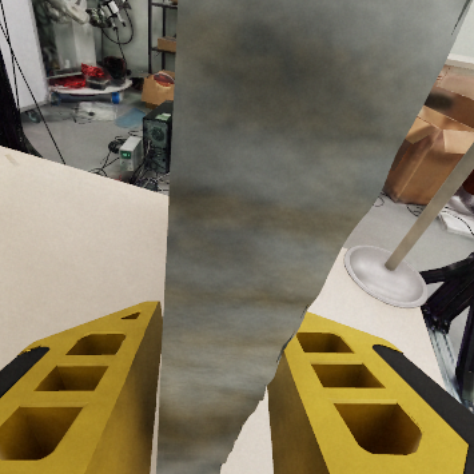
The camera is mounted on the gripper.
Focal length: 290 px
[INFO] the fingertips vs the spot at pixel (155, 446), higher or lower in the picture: Higher.
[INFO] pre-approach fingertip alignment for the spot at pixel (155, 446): Left 6.1 cm; down 28.5 cm.
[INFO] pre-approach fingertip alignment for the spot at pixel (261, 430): Right 5.3 cm; down 29.6 cm.
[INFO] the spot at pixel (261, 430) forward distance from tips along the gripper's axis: 10.7 cm.
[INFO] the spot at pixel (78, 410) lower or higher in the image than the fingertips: Lower.
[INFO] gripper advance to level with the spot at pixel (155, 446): 8.6 cm.
